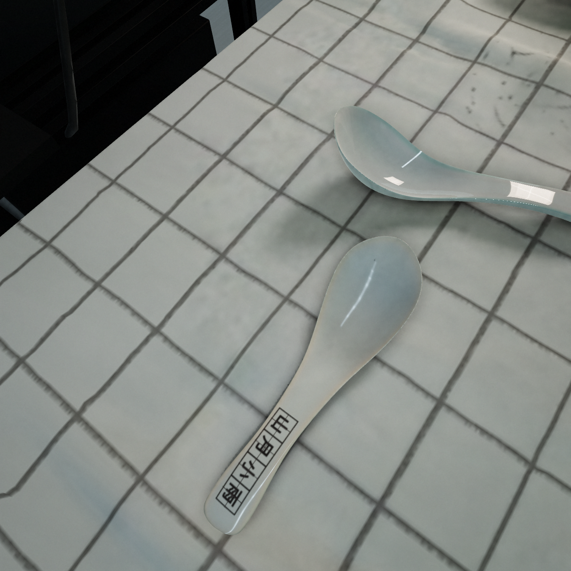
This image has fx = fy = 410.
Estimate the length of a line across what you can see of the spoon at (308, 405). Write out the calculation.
Actual span ≈ 12.7 cm
Opposite edges: (237, 533), (402, 240)
Span in pixels = sqrt((402 - 237)^2 + (533 - 240)^2) = 336 px
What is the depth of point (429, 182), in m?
0.210
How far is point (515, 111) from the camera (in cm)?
23.2
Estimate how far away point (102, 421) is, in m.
0.171
